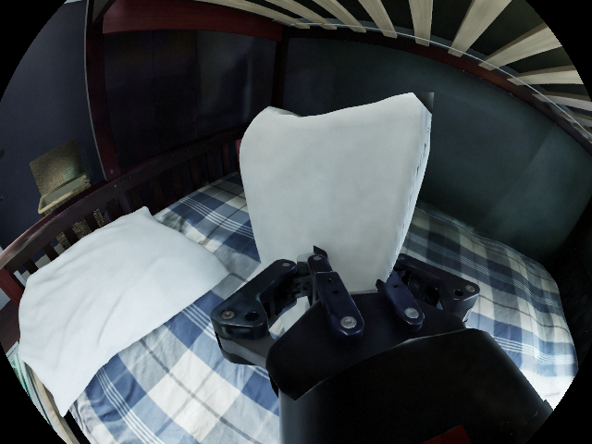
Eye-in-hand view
- Can you tell how much farther the camera is from point 544,235 than from the white pillow at 308,192?
[a] 22.4 inches
[b] 37.1 inches
[c] 61.3 inches
- a
- How far back from the lens is point 422,66?
[a] 29.8 inches
[b] 13.6 inches
[c] 65.5 inches
[d] 144.1 inches
- a
- Point 325,241 nearer to the lens than point 147,210?
[a] No
[b] Yes
- b
- How far away from the viewer does point 131,312 sit?
[a] 10.4 inches
[b] 14.6 inches
- b
